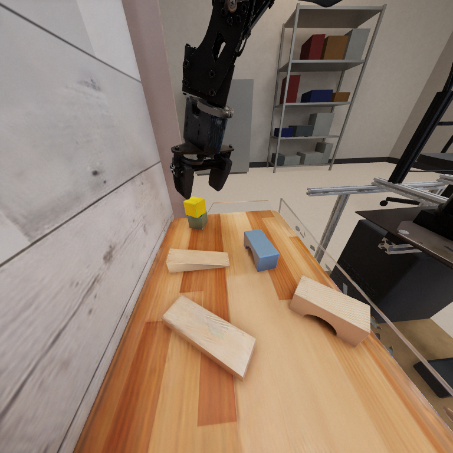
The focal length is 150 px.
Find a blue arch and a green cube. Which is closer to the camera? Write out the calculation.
Blue arch: at (263, 249), depth: about 21.2 cm
Green cube: at (194, 222), depth: about 30.1 cm
Comparison: 21.2 < 30.1
Closer to the camera: blue arch
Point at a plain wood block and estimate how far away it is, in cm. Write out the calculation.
Pixel: (181, 319)
Opposite edges: (172, 304), (249, 360)
Size in the image = sqrt((249 - 172)^2 + (360 - 304)^2) = 95 px
Actual size: about 8.9 cm
Depth = focal length * actual size / size in the image = 150 * 8.9 / 95 = 14.1 cm
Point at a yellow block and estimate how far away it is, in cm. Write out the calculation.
Pixel: (194, 206)
Opposite edges: (184, 208), (205, 206)
Size in the image = sqrt((205 - 184)^2 + (208 - 206)^2) = 21 px
Actual size: about 3.8 cm
Depth = focal length * actual size / size in the image = 150 * 3.8 / 21 = 27.1 cm
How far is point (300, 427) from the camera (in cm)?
10.5
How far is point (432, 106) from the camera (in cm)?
32.3
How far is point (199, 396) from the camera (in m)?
0.119
